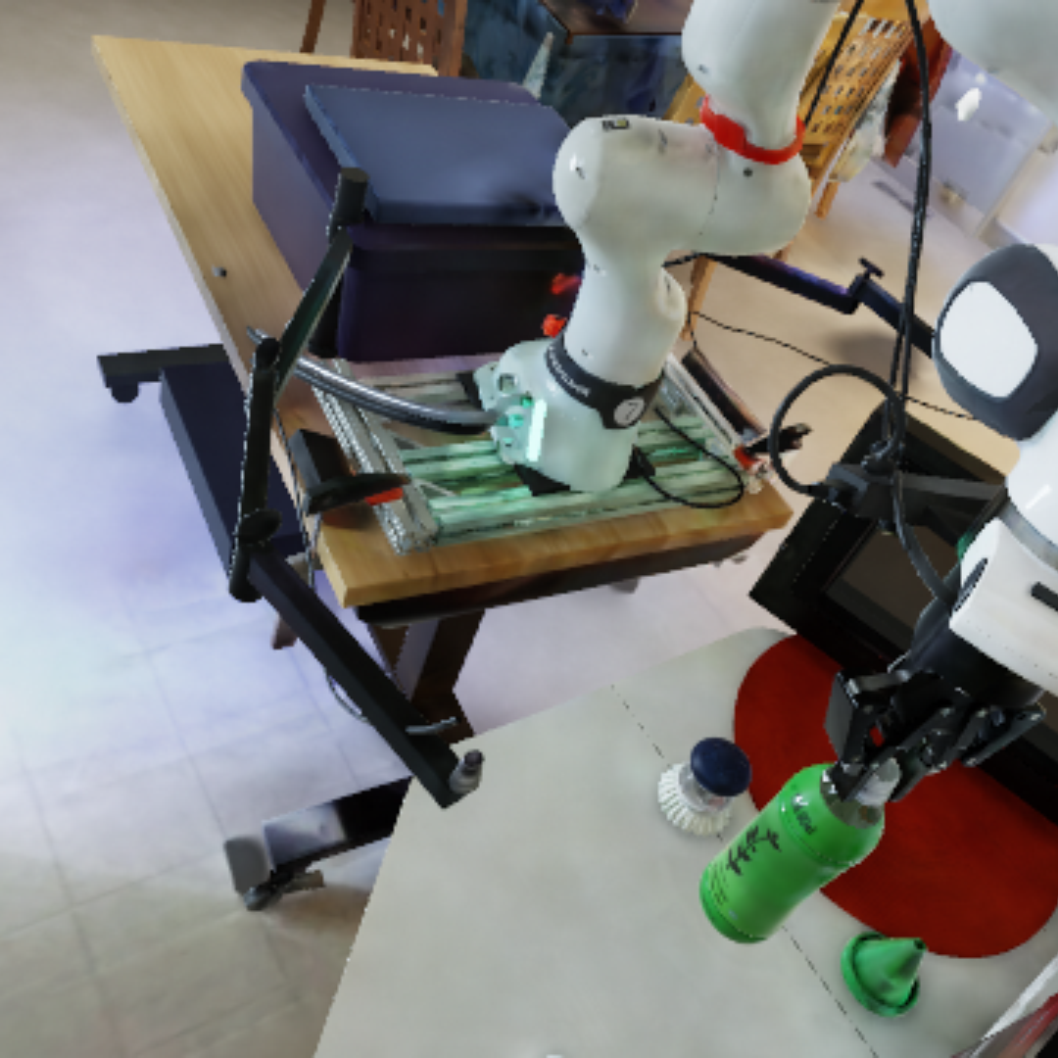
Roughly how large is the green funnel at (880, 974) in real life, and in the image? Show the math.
Physical size ≈ 6.1 cm
Edges: (875, 1013), (885, 938)
Size in pixels = √((885 - 875)² + (1013 - 938)²) = 76 px
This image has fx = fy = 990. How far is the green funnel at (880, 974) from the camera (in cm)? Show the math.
Depth = focal length · physical size / size in pixels = 990 · 6.1 / 76 = 79.5 cm
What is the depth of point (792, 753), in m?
1.01
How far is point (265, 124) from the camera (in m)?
1.23
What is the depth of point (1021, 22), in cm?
54.0
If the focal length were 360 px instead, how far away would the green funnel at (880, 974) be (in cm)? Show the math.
Depth = focal length · physical size / size in pixels = 360 · 6.1 / 76 = 28.9 cm
